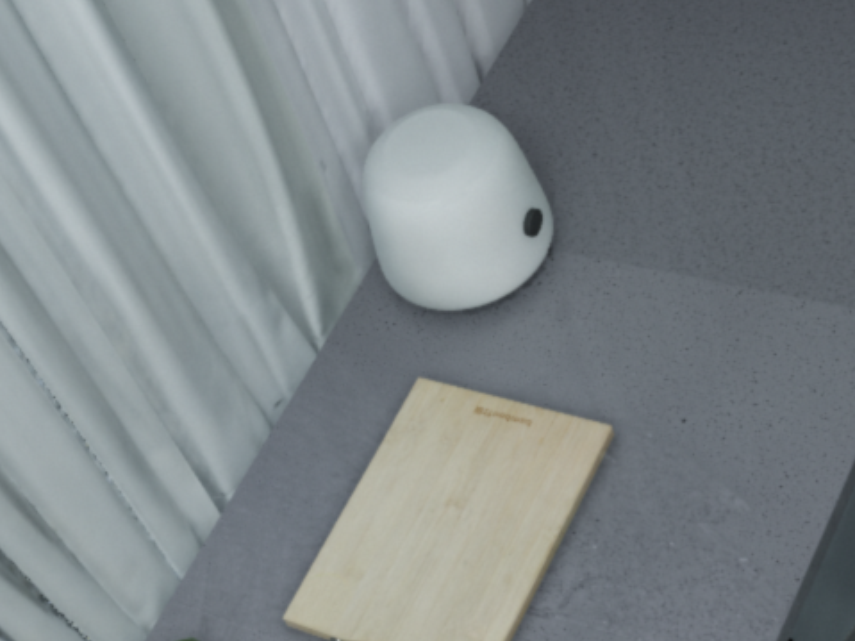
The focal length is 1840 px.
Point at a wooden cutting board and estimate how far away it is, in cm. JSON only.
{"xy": [459, 459], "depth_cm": 194.3}
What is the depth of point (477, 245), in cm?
199.6
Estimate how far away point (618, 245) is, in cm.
206.9
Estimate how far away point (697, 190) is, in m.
2.08
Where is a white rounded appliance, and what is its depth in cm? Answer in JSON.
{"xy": [450, 174], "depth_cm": 196.6}
